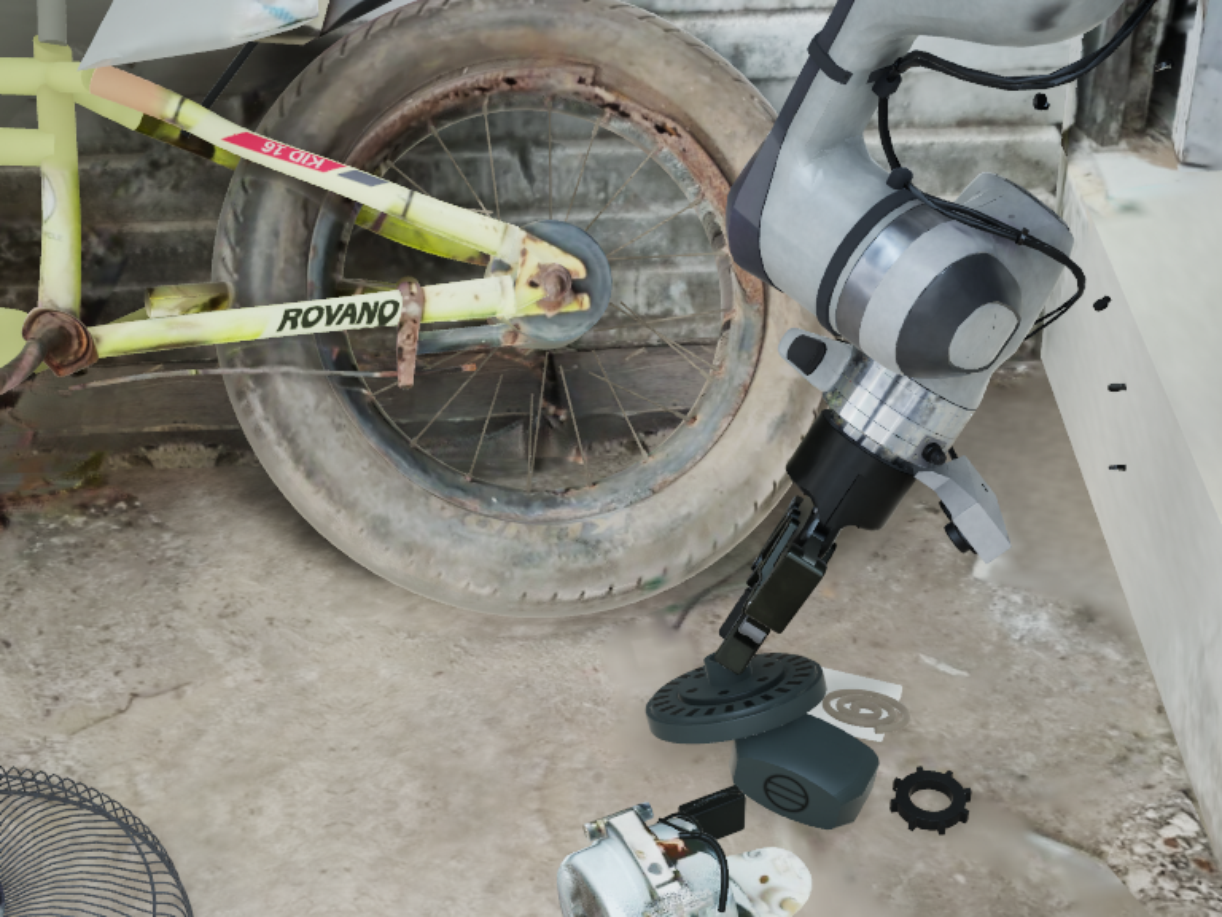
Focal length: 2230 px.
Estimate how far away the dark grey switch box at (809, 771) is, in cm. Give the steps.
Real span ≈ 8.8 cm
Edge pixels: (743, 738), (867, 800)
Span in pixels = sqrt((867 - 743)^2 + (800 - 738)^2) = 139 px
Distance from the camera = focal length * real span / span in pixels = 2230 * 8.8 / 139 = 141.2 cm
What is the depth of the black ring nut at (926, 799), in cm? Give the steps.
Real span ≈ 4.5 cm
Edge pixels: (895, 794), (965, 806)
Span in pixels = sqrt((965 - 895)^2 + (806 - 794)^2) = 71 px
Distance from the camera = focal length * real span / span in pixels = 2230 * 4.5 / 71 = 141.3 cm
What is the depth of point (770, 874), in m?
1.10
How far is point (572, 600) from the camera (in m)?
1.57
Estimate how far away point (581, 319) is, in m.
1.55
